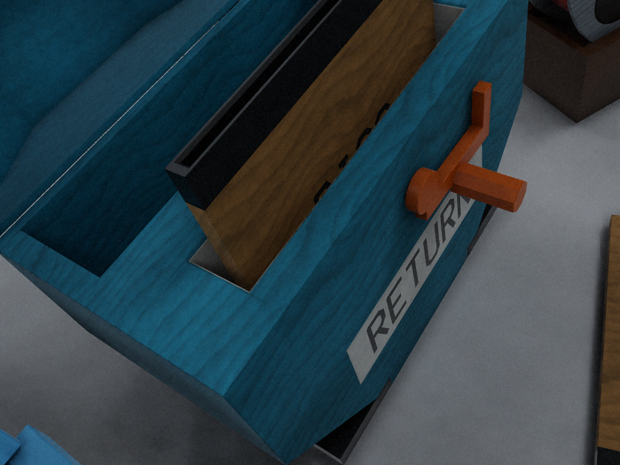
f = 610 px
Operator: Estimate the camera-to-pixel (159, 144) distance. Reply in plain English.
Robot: It's roughly 25.2 centimetres from the lens.
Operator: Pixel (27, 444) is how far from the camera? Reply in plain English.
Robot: The depth is 12.0 centimetres.
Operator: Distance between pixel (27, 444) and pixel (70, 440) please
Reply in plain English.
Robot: Best guess: 19.6 centimetres.
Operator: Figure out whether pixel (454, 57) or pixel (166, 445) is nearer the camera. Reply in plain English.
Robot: Pretty sure it's pixel (454, 57).
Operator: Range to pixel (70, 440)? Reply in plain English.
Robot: 29.7 centimetres from the camera.
